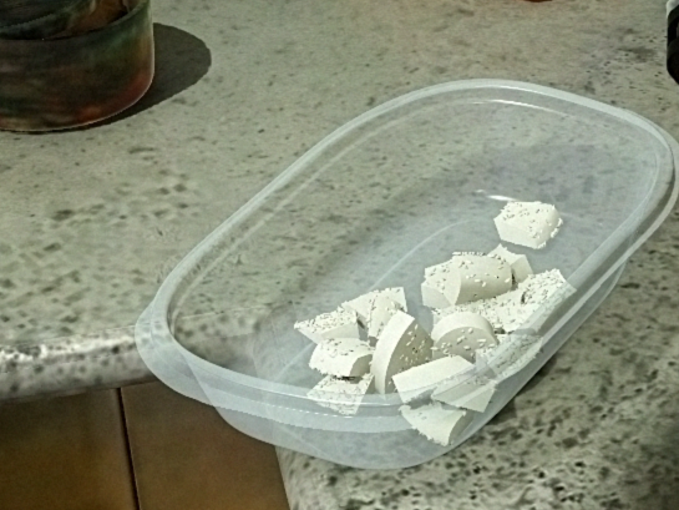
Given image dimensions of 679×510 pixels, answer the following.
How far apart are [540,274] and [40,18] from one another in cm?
30.1

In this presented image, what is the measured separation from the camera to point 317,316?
0.921 m

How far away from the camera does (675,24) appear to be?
22.74 inches

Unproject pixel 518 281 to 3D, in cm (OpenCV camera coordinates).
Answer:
(7.5, 1.1, 91.7)

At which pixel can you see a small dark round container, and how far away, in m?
(45, 85), 1.065 m

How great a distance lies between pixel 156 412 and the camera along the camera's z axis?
981mm

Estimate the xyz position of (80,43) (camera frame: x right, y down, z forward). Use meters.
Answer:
(-0.124, -0.102, 1.057)

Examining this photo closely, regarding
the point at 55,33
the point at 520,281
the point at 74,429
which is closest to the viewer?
the point at 520,281

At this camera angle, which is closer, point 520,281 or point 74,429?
point 520,281

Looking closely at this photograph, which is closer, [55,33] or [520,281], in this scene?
[520,281]

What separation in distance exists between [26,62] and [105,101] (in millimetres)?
44

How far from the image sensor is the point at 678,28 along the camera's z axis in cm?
57.4

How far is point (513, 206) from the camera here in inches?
38.15

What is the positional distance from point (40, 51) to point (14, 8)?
0.138ft

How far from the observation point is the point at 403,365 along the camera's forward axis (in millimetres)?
869

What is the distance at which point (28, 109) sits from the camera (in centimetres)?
107.3

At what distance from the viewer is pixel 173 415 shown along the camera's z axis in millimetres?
983

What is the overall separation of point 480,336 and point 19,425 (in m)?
0.225
